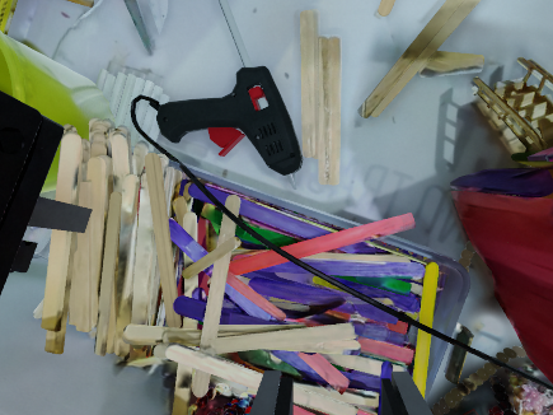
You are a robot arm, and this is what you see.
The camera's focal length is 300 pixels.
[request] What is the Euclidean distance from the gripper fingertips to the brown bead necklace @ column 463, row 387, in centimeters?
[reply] 24.6 cm
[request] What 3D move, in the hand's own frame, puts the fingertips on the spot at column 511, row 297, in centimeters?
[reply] 11.7 cm right, then 2.0 cm down, then 11.4 cm forward
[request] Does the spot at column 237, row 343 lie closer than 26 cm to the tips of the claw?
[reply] yes
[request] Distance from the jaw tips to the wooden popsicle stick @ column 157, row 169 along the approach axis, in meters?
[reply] 0.118 m
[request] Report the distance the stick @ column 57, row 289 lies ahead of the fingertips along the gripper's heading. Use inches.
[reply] 3.5 in
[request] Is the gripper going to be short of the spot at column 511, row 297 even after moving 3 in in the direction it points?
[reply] yes
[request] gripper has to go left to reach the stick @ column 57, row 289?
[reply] yes
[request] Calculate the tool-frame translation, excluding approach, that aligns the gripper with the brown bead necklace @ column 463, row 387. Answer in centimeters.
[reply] 12.0 cm right, then 12.2 cm down
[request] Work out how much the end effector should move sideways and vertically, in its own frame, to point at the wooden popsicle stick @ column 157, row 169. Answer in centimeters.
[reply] 10.3 cm left, then 5.9 cm up
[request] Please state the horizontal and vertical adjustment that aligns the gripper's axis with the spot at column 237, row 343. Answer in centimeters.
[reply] 5.3 cm left, then 4.8 cm down
